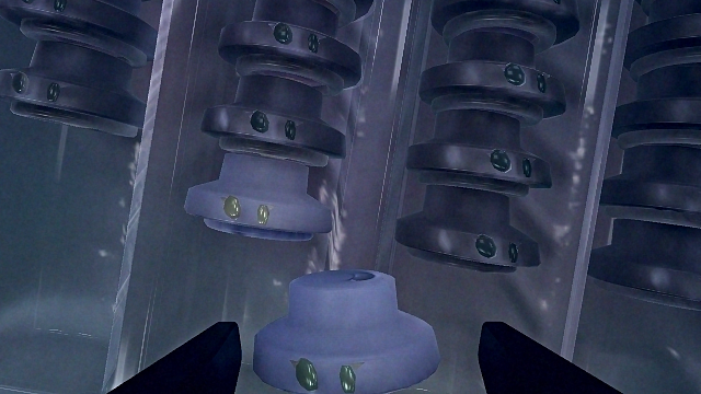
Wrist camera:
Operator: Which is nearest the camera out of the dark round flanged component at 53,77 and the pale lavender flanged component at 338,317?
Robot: the pale lavender flanged component
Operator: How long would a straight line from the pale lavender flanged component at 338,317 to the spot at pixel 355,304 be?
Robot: 0.4 centimeters
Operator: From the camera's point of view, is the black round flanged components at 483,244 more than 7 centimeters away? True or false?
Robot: true
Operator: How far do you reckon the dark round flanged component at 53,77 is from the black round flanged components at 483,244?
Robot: 10.9 centimeters
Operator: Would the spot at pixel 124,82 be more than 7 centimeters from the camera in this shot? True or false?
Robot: true
